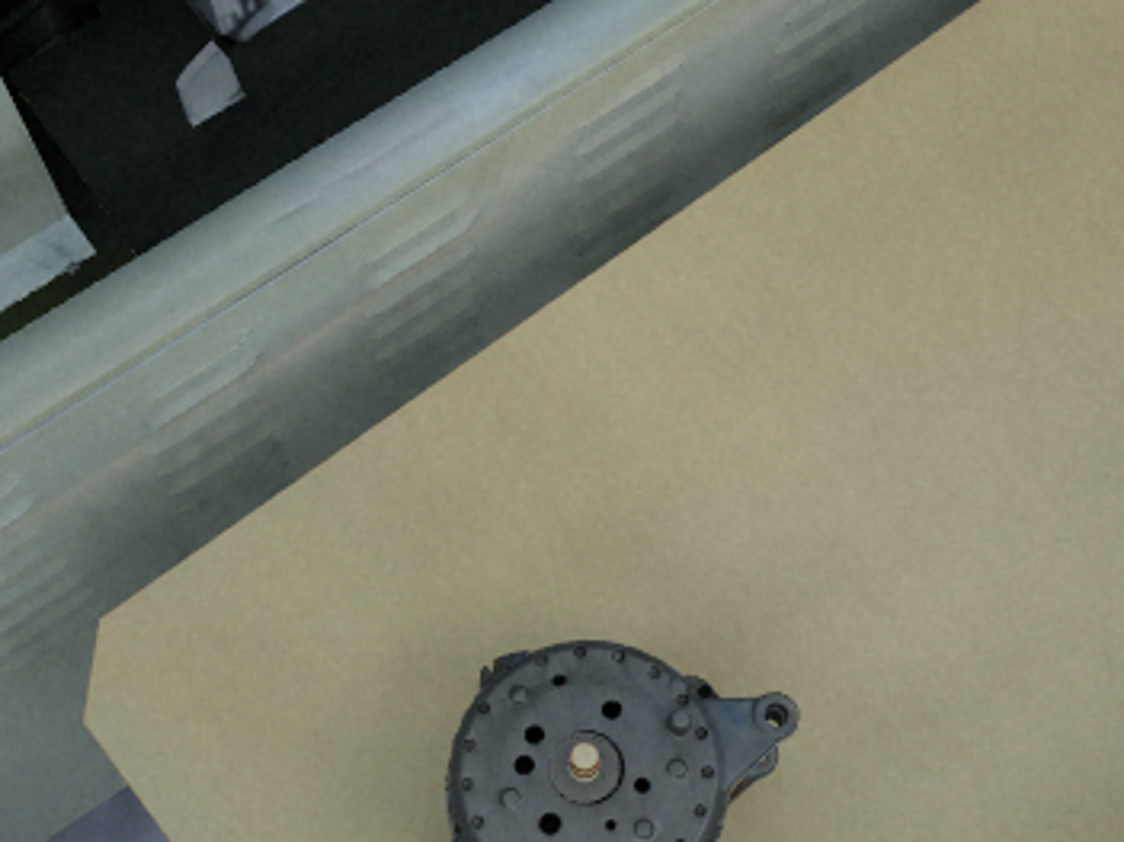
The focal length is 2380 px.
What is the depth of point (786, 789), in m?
1.25
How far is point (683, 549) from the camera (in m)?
1.28
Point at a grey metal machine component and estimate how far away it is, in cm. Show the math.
Location: (664, 753)
Edge pixels: (451, 742), (723, 826)
Apparent span = √((723 − 451)² + (826 − 742)²) = 285 px
True span ≈ 13.2 cm
Depth = focal length × true span ÷ apparent span = 2380 × 13.2 ÷ 285 = 110.2 cm
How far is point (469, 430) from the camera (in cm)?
129.7
